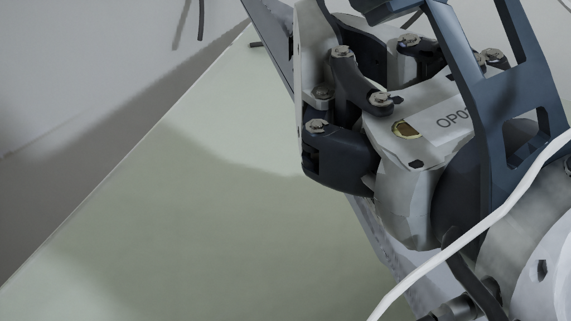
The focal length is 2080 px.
- the spot at <82, 233> distance to camera: 44.1 inches
- the spot at <184, 272> distance to camera: 43.4 inches
- the spot at <403, 251> distance to camera: 38.4 inches
- the spot at <198, 168> distance to camera: 46.5 inches
- the spot at <280, 273> distance to camera: 43.7 inches
- the spot at <257, 317> distance to camera: 42.4 inches
